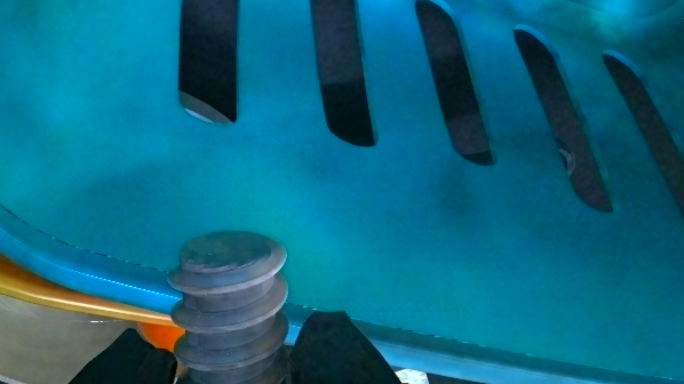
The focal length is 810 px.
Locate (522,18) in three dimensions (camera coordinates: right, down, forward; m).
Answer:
(0.055, -0.053, 0.249)

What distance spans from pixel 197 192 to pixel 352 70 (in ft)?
0.403

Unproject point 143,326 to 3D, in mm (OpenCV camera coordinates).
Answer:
(-64, 44, 260)

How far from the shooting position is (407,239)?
16.2 centimetres

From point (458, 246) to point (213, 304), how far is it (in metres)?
0.099

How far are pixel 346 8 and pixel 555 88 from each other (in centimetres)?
7.8

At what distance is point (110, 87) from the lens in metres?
0.150

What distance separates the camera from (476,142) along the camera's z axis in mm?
281

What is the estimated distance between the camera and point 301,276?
5.63 inches

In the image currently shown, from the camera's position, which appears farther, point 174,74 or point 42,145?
point 174,74

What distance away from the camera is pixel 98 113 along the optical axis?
144mm

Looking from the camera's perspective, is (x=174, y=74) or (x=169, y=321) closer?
(x=169, y=321)

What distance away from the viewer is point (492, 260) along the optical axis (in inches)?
6.67

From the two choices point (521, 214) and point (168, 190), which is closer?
point (168, 190)

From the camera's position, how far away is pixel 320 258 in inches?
5.83

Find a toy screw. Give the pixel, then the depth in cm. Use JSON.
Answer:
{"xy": [233, 344], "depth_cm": 7.7}

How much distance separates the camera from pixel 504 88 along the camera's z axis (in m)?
0.218
